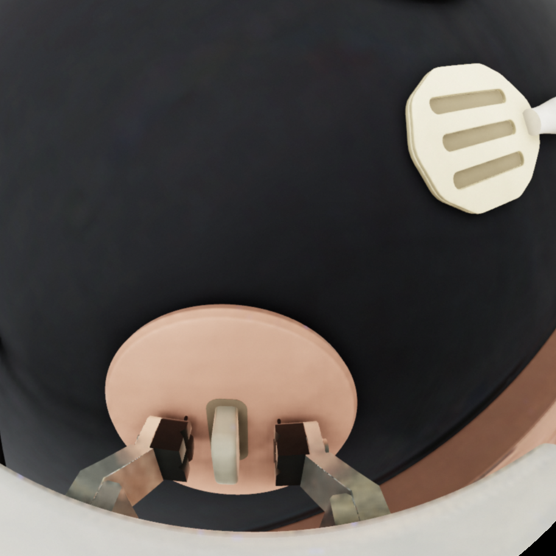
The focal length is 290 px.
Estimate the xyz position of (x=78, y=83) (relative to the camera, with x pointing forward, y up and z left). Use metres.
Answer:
(0.073, 0.073, 0.078)

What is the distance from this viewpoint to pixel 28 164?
3.10 inches

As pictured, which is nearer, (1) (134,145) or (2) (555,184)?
(1) (134,145)

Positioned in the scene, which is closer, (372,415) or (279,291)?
(279,291)

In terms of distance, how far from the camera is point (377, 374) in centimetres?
11.5

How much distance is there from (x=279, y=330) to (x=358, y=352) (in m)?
0.042

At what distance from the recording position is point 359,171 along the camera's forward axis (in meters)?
0.093

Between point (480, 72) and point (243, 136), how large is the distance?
0.110 meters

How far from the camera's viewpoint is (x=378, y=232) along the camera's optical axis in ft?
0.325

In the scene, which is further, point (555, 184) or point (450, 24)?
point (555, 184)

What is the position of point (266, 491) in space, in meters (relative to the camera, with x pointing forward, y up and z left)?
(0.109, -0.100, 0.003)

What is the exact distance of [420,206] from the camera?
9.8 cm

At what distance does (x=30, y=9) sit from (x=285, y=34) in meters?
0.136

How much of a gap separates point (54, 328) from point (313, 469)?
0.114 m

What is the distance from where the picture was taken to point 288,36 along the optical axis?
3.06 inches

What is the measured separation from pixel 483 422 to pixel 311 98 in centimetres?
19.1

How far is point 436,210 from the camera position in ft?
0.326

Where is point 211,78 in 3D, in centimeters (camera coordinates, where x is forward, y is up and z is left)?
(8.0, 6.8, 2.2)

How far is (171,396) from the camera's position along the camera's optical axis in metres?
0.091

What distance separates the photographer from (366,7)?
76 millimetres

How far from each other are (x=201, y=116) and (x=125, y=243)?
52mm
